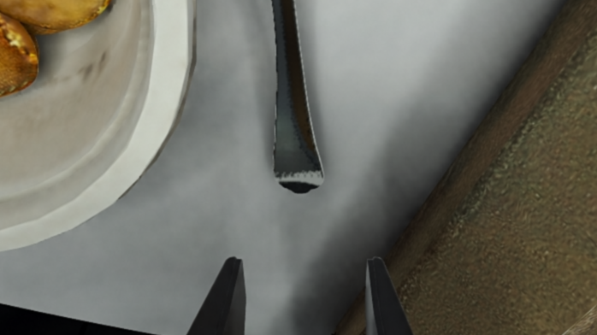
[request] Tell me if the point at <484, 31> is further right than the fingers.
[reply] yes
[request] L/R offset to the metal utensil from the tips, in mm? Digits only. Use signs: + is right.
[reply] -6
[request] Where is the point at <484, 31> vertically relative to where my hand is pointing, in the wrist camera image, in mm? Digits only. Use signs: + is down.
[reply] -28
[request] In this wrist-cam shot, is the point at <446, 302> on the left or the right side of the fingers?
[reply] right
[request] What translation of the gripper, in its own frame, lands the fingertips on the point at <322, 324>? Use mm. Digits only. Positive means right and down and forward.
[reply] [2, 131, 105]
